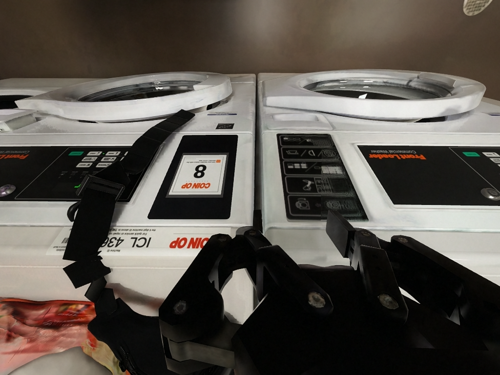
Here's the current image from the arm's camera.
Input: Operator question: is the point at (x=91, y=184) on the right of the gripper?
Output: no
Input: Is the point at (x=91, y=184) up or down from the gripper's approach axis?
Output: Go up.
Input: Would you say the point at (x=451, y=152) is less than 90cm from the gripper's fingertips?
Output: yes
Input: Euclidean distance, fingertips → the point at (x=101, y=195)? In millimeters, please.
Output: I estimate 229mm.
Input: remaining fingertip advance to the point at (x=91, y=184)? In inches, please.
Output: 2.2in or so.
